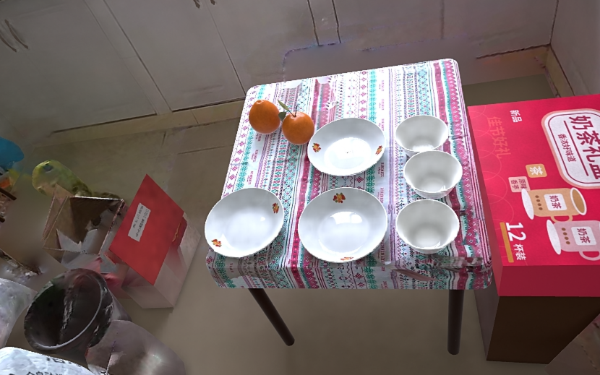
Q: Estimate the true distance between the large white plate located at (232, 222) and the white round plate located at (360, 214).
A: around 281 mm
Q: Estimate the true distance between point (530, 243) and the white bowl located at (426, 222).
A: around 181 mm
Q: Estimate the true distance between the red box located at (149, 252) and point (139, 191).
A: around 195 mm
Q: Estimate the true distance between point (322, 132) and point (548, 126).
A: around 481 mm
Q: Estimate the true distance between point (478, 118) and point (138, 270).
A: around 1047 mm
